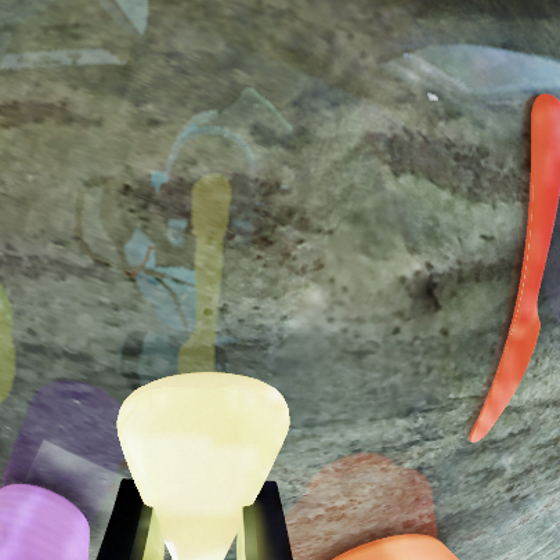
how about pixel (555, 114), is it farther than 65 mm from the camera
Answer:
Yep
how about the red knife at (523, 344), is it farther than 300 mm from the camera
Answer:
Nope
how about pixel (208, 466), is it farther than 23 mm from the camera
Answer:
Yep
